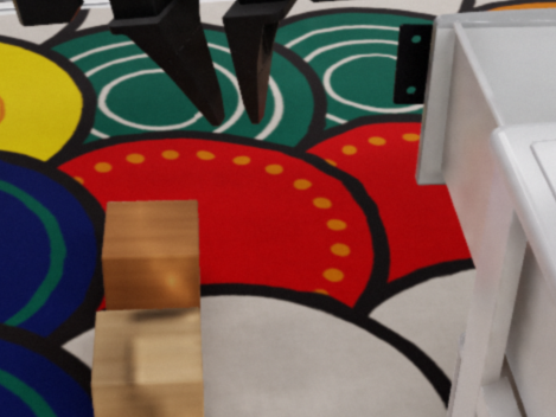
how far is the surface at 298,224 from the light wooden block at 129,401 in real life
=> ~0.207 m
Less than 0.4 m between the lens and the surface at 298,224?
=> no
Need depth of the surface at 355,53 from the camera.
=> ~0.846 m
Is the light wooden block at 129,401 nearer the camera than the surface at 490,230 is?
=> no
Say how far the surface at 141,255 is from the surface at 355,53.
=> ~0.349 m
